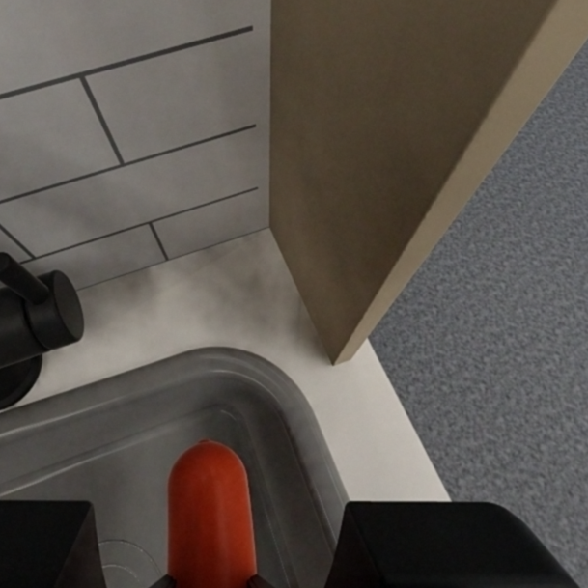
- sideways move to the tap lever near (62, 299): Left 0.054 meters
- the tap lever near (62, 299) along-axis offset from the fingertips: 0.039 meters
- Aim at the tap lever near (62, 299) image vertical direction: Up
